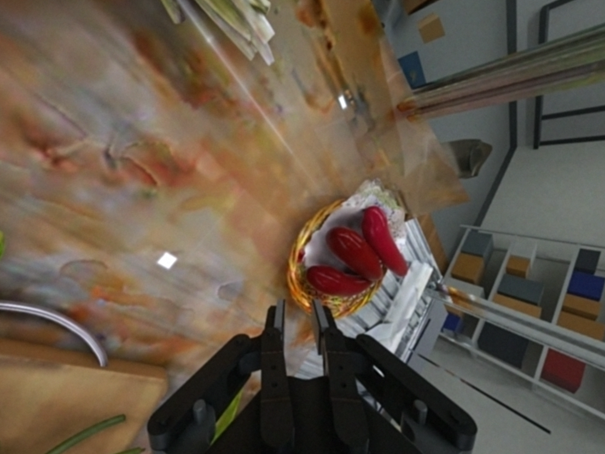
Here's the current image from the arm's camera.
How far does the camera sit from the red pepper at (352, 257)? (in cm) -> 27.9 centimeters
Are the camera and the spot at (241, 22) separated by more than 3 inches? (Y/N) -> Y
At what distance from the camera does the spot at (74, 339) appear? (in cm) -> 15.4 centimeters
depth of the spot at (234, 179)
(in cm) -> 21.4 centimeters
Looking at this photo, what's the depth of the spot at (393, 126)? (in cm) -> 28.3 centimeters
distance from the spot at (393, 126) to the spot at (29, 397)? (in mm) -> 421 millimeters
